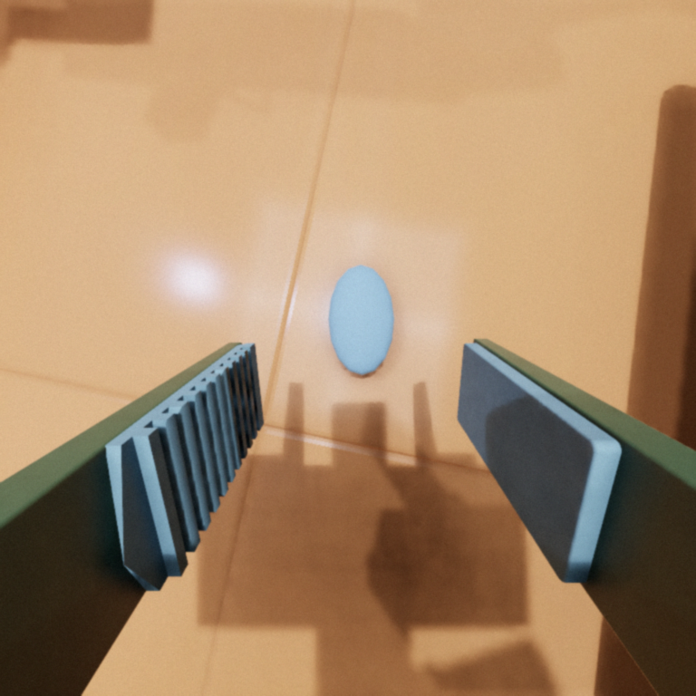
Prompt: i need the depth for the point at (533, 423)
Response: 4.9cm

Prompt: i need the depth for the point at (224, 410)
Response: 6.1cm

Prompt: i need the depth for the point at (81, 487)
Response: 3.3cm

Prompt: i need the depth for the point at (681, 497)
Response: 3.0cm

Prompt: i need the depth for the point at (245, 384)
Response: 7.3cm

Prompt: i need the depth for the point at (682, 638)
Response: 3.0cm

